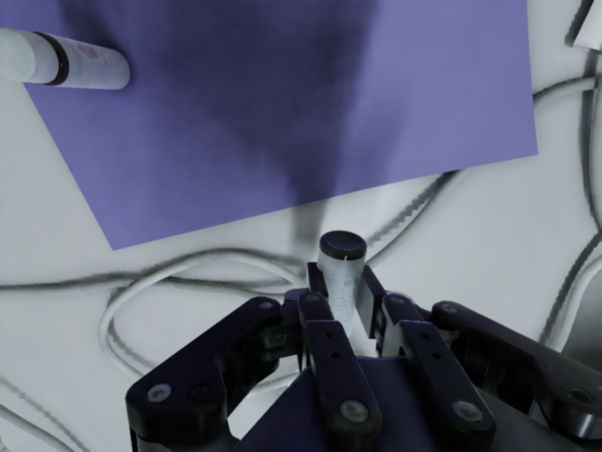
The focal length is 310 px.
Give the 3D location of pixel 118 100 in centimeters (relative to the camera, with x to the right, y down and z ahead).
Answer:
(-12.7, -8.7, 21.4)

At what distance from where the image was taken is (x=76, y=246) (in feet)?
0.86

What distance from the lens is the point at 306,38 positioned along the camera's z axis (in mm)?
196

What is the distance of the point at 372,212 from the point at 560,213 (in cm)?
14.4

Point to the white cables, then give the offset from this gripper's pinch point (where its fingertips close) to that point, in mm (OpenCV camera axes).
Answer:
(267, 264), offset (-46, 1, 77)

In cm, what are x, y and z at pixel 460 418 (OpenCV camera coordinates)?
(3.4, 4.1, 6.6)

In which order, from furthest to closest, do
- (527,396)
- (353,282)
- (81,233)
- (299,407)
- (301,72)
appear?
1. (81,233)
2. (301,72)
3. (353,282)
4. (527,396)
5. (299,407)

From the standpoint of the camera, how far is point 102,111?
217mm

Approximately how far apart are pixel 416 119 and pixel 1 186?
0.32 m

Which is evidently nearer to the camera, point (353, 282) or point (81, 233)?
point (353, 282)

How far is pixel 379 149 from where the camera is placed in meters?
0.22

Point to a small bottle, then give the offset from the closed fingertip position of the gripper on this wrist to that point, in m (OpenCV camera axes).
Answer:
(48, 62), offset (-0.135, -0.105, -0.027)

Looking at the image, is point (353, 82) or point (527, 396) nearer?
point (527, 396)

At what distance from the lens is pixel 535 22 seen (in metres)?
0.19

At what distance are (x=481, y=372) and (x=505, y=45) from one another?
7.57 inches

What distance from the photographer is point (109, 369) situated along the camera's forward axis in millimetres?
317

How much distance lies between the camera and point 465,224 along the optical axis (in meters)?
0.24

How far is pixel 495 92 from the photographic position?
0.20 meters
